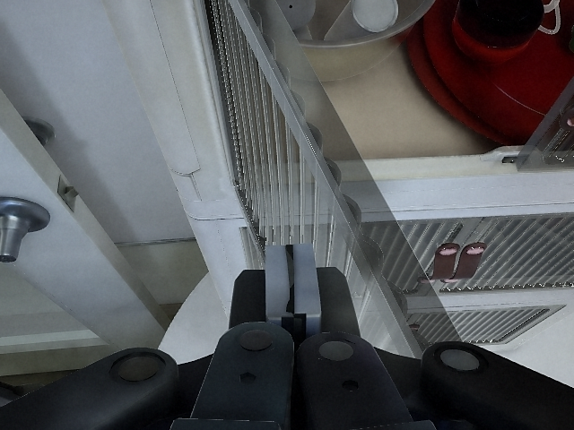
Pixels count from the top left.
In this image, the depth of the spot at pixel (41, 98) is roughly 702 mm.
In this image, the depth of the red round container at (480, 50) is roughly 408 mm.
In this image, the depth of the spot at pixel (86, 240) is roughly 792 mm.
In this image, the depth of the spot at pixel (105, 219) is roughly 1023 mm.
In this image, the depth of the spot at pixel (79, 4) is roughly 574 mm.
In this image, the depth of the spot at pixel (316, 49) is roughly 361 mm.
